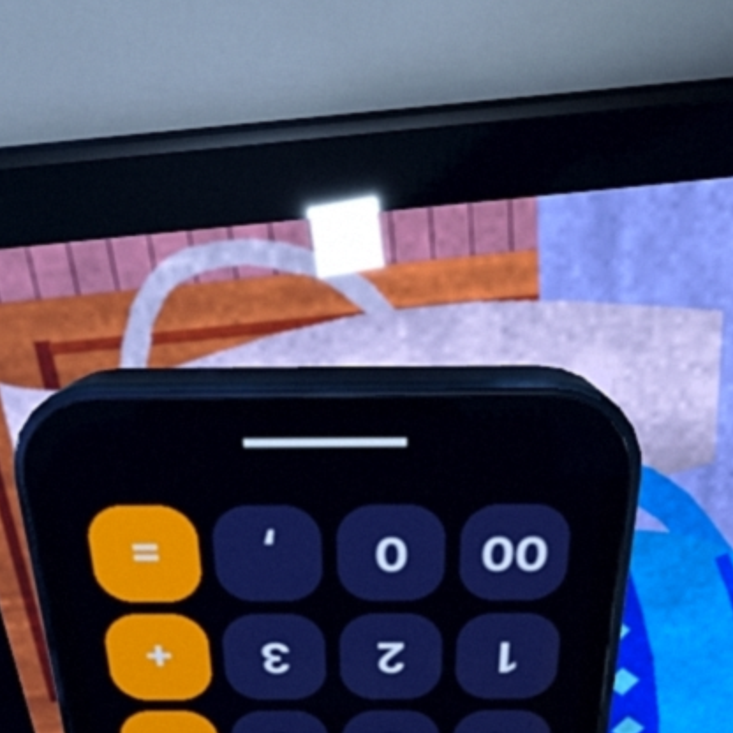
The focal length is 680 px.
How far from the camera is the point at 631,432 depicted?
0.078m

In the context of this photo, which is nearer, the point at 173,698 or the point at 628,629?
the point at 173,698

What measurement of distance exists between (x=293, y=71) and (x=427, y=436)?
72 millimetres

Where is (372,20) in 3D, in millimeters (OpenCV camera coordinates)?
(1, -56, 117)

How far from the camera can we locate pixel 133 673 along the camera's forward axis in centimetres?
8.7

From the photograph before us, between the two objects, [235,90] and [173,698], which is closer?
[173,698]

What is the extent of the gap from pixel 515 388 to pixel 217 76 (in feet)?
0.252

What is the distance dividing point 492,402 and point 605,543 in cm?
2.3

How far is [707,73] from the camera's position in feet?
0.394

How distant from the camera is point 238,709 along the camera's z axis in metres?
0.088

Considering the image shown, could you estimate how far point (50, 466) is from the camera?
0.263 ft

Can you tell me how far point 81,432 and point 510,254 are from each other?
6.9 cm

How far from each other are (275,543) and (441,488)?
0.022 metres

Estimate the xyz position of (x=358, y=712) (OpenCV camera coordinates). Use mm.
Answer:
(-1, 47, 88)

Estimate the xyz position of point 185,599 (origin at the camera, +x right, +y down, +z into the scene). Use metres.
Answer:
(-0.023, 0.030, 0.084)

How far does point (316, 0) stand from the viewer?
0.116 meters

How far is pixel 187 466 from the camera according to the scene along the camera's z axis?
0.262ft

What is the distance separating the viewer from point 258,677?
87mm

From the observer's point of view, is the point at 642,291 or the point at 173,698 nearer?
the point at 173,698

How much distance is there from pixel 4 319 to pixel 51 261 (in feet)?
0.040

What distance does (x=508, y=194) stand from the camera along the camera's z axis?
0.108 m
